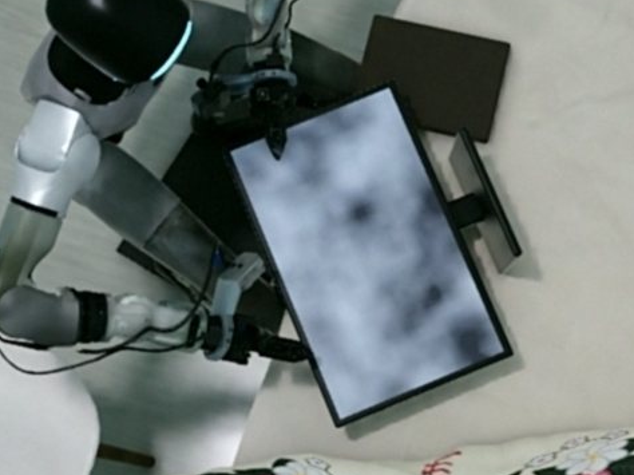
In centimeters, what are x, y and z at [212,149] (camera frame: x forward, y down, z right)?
(231.4, -15.5, -18.5)

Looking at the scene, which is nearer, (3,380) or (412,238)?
(412,238)

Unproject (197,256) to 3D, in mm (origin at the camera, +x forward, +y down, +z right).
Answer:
(1838, 26, -167)

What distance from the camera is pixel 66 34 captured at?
1.320m

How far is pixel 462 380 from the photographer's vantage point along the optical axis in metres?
1.780

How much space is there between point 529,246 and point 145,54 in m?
0.705

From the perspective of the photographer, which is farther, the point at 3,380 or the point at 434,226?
the point at 3,380

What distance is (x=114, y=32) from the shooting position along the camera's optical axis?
130.3 centimetres

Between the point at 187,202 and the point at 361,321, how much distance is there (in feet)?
2.222

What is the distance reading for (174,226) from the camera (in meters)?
1.826

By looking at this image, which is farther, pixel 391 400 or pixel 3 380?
pixel 3 380

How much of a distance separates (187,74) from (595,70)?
2.658 ft

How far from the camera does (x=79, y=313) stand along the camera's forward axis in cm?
152.1

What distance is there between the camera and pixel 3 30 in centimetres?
241.1

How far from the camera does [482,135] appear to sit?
1831 mm

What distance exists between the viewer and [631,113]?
184.7cm

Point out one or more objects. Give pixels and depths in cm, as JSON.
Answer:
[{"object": "monitor", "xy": [325, 221], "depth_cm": 172.8}]

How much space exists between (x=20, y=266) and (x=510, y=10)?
0.815 metres
